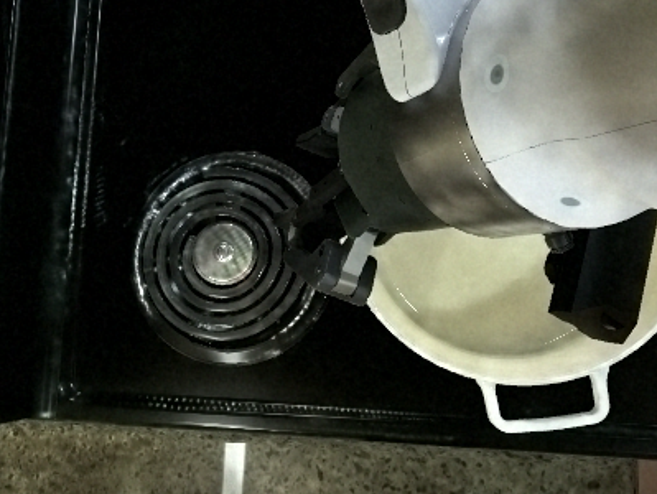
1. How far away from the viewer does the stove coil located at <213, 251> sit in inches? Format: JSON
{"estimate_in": 27}
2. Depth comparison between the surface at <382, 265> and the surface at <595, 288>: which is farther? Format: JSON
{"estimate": "surface at <382, 265>"}
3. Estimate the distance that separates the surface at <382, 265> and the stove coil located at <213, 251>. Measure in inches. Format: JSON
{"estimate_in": 6}
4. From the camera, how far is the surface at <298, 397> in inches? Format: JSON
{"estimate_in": 26}
